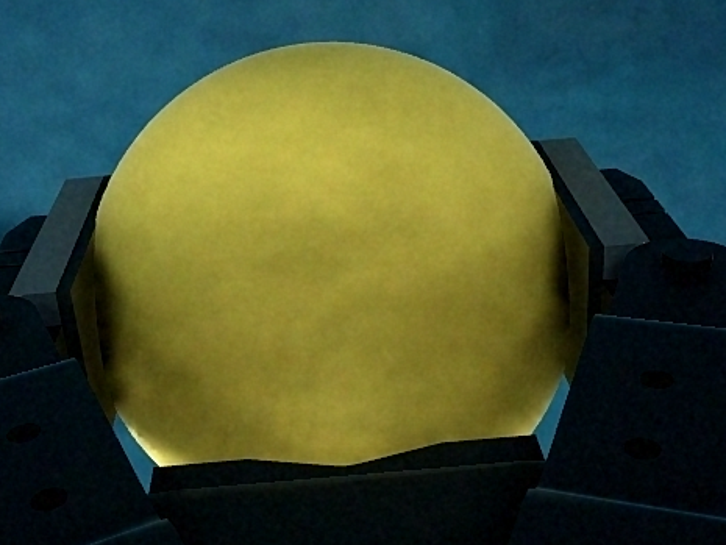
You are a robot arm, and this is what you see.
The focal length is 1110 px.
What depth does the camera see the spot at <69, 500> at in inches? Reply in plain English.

The camera sees the spot at <69, 500> at a depth of 3.0 inches.

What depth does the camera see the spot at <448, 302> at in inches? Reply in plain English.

The camera sees the spot at <448, 302> at a depth of 4.5 inches.

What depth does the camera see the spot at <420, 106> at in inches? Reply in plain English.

The camera sees the spot at <420, 106> at a depth of 4.8 inches.

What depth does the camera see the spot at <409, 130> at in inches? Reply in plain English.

The camera sees the spot at <409, 130> at a depth of 4.7 inches.

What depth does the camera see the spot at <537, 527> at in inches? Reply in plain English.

The camera sees the spot at <537, 527> at a depth of 2.6 inches.

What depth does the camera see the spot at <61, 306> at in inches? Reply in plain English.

The camera sees the spot at <61, 306> at a depth of 4.6 inches.

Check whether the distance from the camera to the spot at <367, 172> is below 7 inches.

Yes

